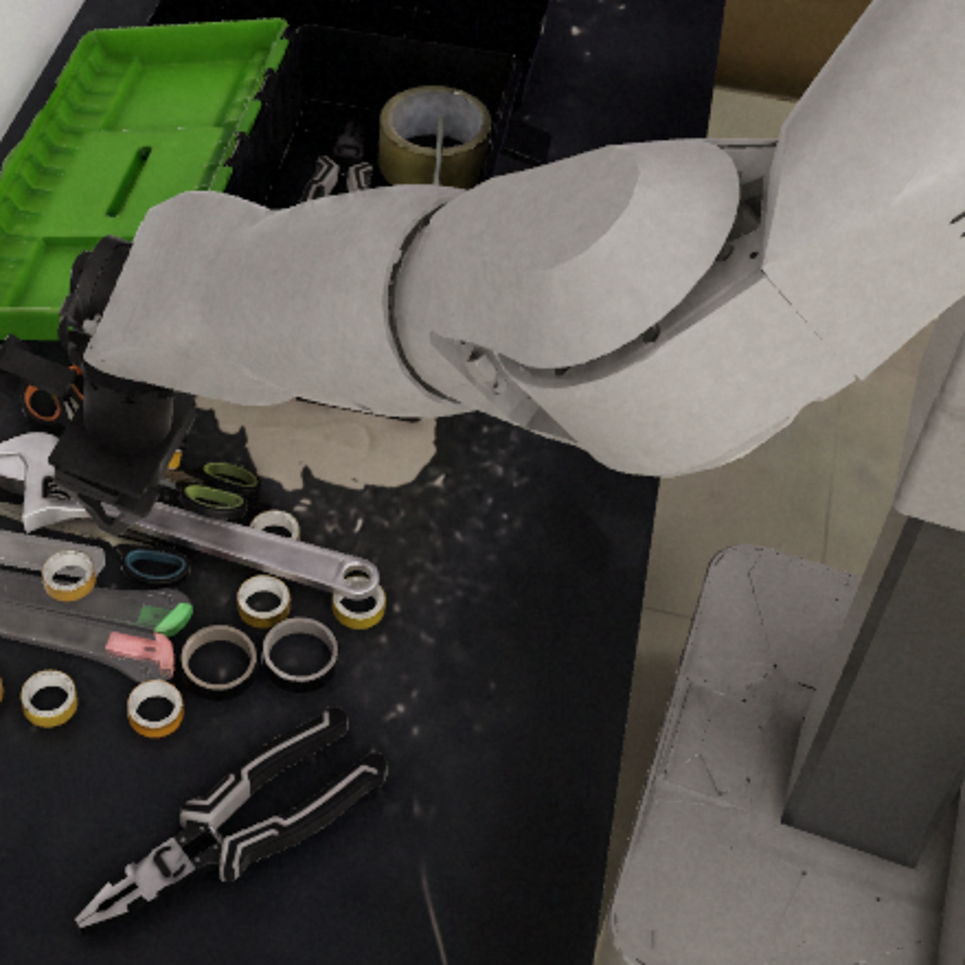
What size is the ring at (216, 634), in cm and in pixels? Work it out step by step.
Real size ~ 5.1 cm
Edge pixels: (179, 663), (258, 663)
Size in pixels = 258 - 179 = 79 px
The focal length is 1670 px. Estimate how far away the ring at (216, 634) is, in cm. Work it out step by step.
Distance = focal length * real size / size in pixels = 1670 * 5.1 / 79 = 107.8 cm
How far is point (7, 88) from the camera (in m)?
1.496
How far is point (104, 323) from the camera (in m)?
0.924
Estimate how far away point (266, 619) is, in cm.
111.3
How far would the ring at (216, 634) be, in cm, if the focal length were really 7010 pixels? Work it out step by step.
Distance = focal length * real size / size in pixels = 7010 * 5.1 / 79 = 452.5 cm
